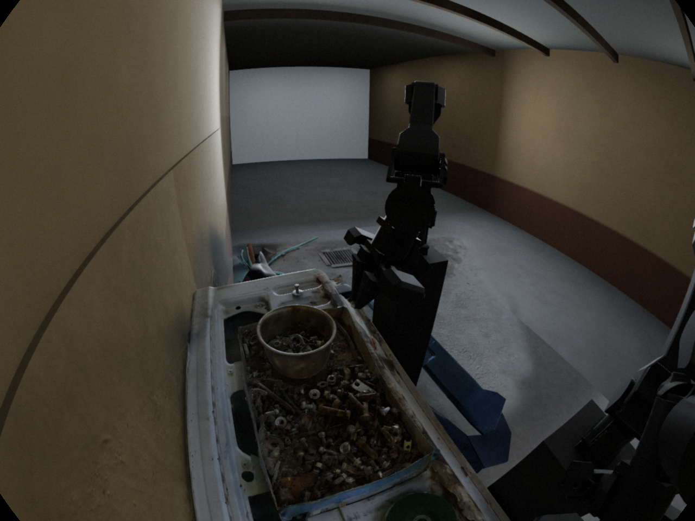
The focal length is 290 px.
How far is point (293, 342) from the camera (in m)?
0.523
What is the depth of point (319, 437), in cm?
39.7
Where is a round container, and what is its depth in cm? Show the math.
Position in the image: (266, 329)
Opposite edges: (256, 328), (330, 351)
Apparent span = √((330 - 256)² + (351 - 328)²) = 77 px
Real span ≈ 13.2 cm
Depth = focal length × real span / apparent span = 290 × 13.2 / 77 = 49.7 cm
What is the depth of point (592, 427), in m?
0.253
